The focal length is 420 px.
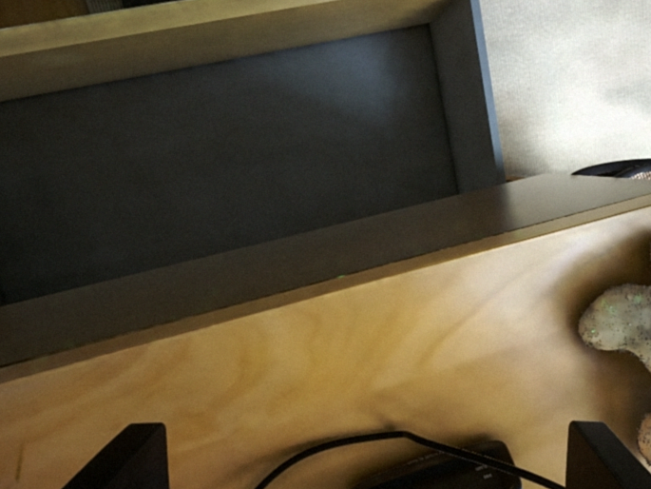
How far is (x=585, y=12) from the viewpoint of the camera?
915 millimetres

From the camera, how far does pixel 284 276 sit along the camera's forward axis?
1.034ft

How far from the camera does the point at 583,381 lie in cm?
25.8

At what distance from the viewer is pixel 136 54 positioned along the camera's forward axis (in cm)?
52.9

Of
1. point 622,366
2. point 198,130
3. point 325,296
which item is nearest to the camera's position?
point 325,296

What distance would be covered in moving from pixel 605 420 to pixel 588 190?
0.613ft

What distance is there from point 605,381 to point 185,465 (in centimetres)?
26.7

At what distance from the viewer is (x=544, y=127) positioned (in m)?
0.97

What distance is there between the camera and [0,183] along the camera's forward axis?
654 mm

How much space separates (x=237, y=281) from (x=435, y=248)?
155 millimetres

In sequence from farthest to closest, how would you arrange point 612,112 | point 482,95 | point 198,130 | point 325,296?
1. point 612,112
2. point 198,130
3. point 482,95
4. point 325,296

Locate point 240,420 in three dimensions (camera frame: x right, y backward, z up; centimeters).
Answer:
(-4.6, -24.9, -9.9)

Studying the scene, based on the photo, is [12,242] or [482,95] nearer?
[482,95]

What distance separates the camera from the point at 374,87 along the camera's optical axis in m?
0.65

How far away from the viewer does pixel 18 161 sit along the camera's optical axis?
64.9 centimetres

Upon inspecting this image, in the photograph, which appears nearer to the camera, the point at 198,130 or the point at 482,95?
the point at 482,95

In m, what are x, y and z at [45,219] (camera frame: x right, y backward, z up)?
(-0.396, -0.667, 0.038)

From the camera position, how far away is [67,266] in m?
0.68

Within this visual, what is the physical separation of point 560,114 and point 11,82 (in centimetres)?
104.7

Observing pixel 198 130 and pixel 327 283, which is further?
pixel 198 130

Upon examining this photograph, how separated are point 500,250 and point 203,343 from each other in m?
0.17

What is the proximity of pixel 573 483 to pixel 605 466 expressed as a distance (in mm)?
16

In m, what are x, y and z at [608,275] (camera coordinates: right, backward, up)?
(0.180, -0.243, -0.020)
